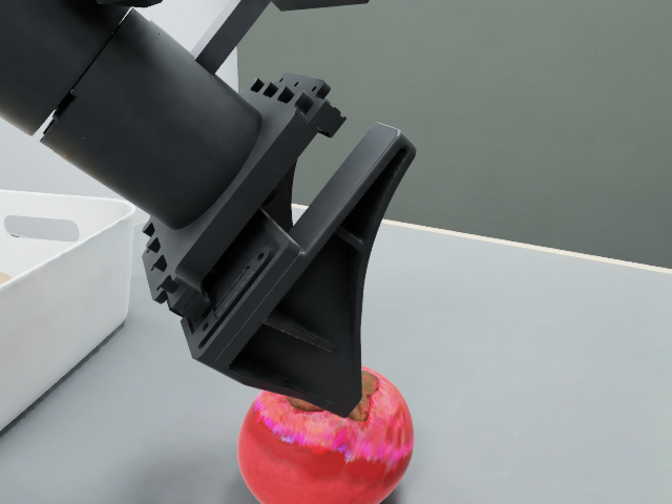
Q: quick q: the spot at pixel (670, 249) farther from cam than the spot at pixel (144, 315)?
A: yes
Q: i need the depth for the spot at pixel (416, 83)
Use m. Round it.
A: 1.5
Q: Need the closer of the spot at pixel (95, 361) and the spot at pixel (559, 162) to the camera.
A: spot at pixel (95, 361)
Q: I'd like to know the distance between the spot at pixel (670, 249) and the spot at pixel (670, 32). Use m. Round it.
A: 0.5
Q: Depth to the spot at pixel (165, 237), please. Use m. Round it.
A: 0.2
